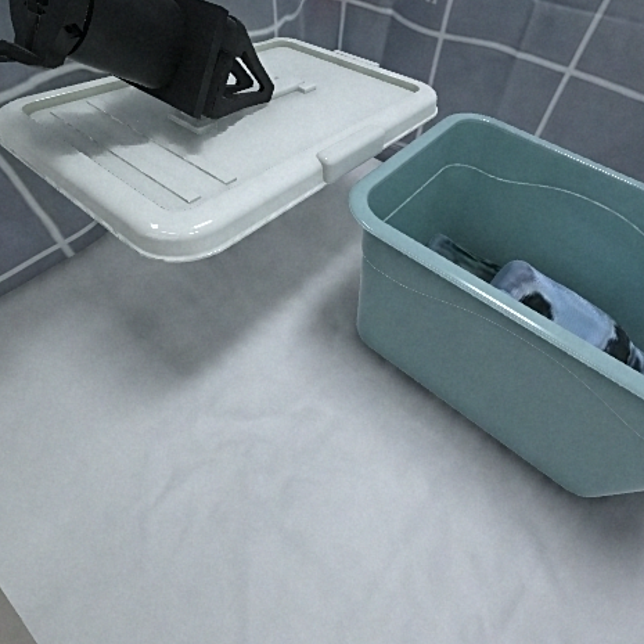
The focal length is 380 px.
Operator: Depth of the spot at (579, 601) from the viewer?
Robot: approximately 0.299 metres
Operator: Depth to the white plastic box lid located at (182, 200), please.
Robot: approximately 0.230 metres
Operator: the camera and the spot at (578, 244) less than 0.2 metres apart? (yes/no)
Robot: no
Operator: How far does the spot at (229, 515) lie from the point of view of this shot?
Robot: approximately 0.319 metres
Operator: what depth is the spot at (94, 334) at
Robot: approximately 0.393 metres
